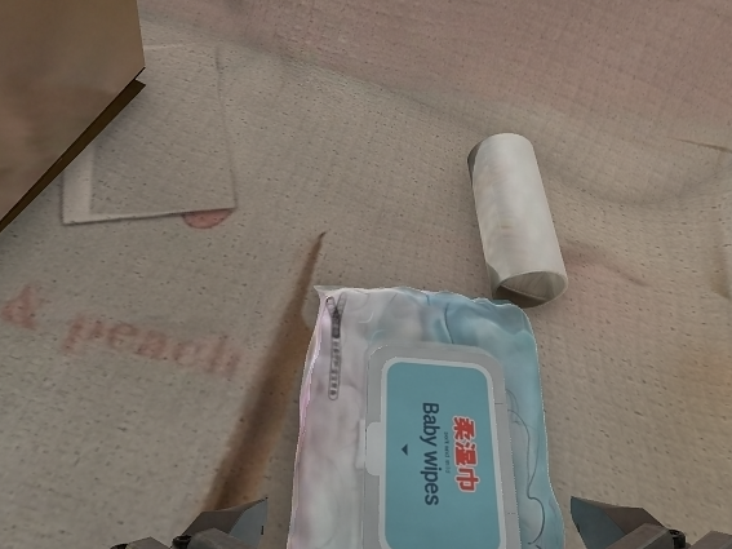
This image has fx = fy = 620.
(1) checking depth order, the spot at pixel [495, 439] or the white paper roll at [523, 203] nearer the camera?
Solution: the spot at pixel [495, 439]
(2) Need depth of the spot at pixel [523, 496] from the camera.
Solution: 25.7 centimeters
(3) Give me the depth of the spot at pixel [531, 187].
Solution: 34.8 centimeters
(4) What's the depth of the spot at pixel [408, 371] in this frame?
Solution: 27.5 centimeters
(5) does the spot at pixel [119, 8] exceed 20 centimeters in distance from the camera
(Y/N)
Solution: Y
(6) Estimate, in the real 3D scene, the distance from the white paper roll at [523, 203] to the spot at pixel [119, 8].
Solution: 24.0 centimeters
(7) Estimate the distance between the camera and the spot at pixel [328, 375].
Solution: 27.1 centimeters
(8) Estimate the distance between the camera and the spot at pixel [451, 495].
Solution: 24.9 centimeters
